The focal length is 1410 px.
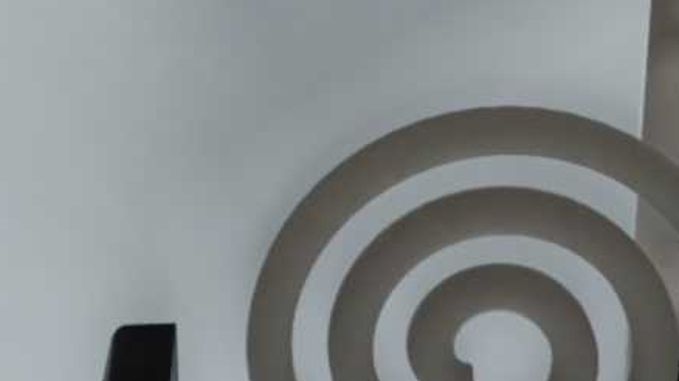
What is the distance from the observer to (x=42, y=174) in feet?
0.516

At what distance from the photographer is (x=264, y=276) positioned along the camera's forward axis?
0.521 ft

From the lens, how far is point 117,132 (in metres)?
0.156

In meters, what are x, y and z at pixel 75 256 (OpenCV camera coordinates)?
(-0.030, 0.008, 0.161)

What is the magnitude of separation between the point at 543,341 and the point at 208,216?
4.3cm

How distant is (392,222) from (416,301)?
0.011 metres

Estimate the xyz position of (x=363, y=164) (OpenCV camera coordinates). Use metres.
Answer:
(0.003, -0.003, 0.155)

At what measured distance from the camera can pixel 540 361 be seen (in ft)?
0.554

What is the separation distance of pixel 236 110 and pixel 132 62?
0.041 ft

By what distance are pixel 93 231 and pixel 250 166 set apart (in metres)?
0.020

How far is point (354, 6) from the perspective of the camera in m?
0.154

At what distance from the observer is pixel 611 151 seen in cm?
15.6

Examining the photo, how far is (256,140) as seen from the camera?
0.518ft

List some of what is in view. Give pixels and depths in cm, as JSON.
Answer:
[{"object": "grey mosquito coil", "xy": [561, 212], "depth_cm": 15.8}]

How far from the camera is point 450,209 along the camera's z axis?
15.7cm
